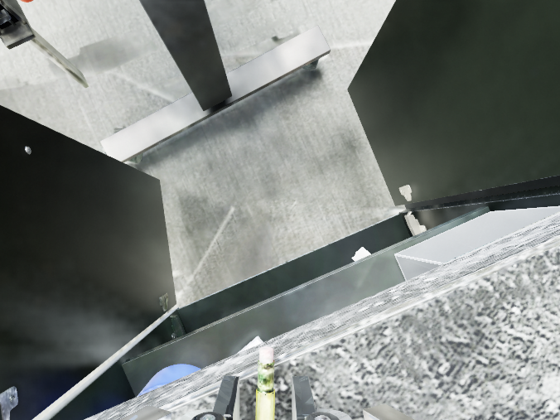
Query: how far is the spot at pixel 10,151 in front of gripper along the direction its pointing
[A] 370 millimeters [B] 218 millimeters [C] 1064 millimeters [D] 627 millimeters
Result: [B]
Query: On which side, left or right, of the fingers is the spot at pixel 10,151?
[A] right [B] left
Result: [B]
